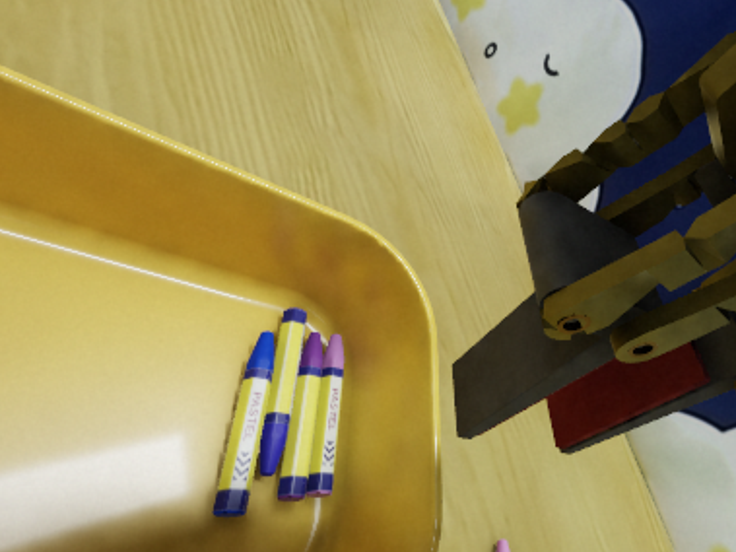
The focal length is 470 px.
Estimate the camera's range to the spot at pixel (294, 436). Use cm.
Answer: Roughly 21.6 cm.
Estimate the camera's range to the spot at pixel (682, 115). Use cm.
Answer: Roughly 7.3 cm.
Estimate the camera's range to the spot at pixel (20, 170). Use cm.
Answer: Roughly 19.6 cm.
